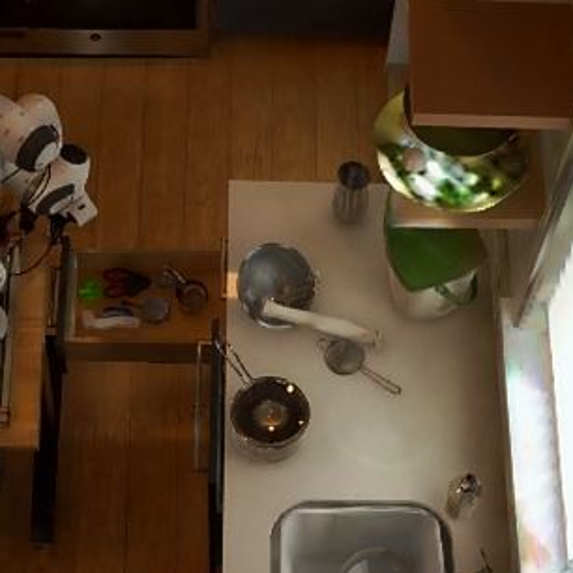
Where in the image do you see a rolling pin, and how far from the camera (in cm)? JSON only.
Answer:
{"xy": [337, 324], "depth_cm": 355.7}

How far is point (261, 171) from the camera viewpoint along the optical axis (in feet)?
16.154

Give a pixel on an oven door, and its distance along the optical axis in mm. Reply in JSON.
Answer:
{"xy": [145, 14], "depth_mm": 4863}

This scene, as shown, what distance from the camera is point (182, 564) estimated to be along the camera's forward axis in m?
4.271

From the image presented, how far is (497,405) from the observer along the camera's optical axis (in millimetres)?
3541

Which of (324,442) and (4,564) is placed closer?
(324,442)

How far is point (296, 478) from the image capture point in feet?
11.252

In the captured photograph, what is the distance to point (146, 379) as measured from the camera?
4.547m

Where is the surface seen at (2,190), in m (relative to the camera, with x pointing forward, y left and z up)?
(4.844, 0.871, 0.295)

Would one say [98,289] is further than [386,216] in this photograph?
Yes

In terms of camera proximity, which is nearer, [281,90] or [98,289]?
[98,289]

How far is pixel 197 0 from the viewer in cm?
482.0

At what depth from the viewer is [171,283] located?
12.991 ft

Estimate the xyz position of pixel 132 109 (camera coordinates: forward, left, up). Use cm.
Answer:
(501.6, 49.1, 56.2)

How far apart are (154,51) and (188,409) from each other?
1225mm

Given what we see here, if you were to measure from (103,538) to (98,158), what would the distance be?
4.136 feet

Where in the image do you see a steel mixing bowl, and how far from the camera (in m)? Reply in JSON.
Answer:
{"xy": [264, 261], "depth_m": 3.631}

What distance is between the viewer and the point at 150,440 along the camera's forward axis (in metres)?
4.450

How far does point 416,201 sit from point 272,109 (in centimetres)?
207.6

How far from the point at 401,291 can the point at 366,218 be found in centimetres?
30.2
